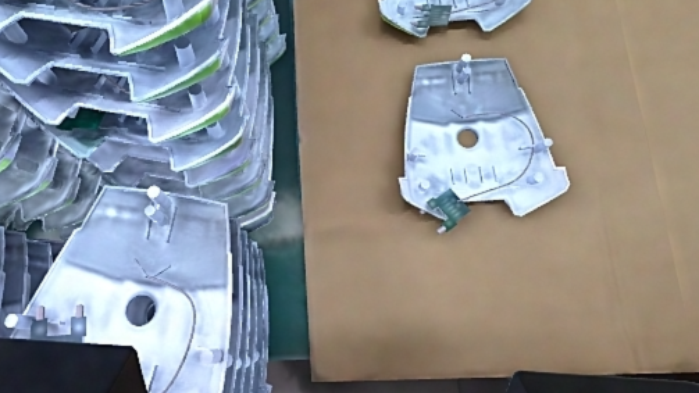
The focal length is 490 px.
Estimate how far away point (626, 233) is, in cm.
32.0
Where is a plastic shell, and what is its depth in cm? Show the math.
Pixel: (456, 107)
Edges: (455, 61), (488, 199)
Size in the image = √((488 − 455)² + (199 − 61)²) = 142 px
Actual size ≈ 9.9 cm
Depth = focal length × actual size ÷ size in the image = 490 × 9.9 ÷ 142 = 34.2 cm
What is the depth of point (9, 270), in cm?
28.2
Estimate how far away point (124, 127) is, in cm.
23.9
